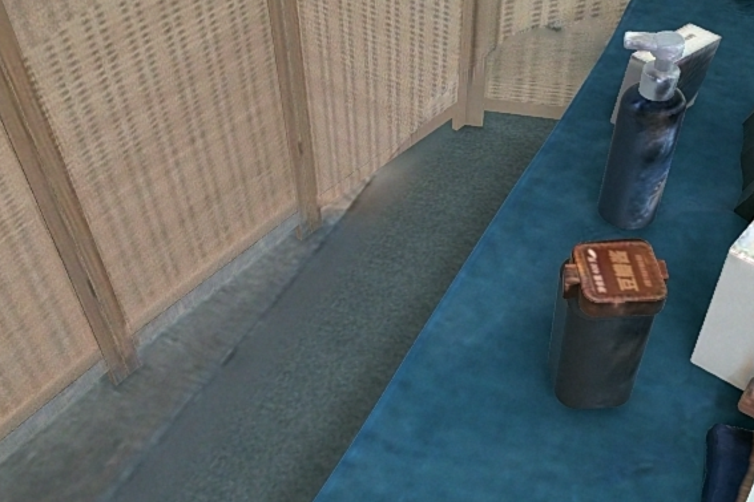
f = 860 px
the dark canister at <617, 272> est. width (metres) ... 0.067
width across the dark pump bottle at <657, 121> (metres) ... 0.049
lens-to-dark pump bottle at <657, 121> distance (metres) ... 0.660
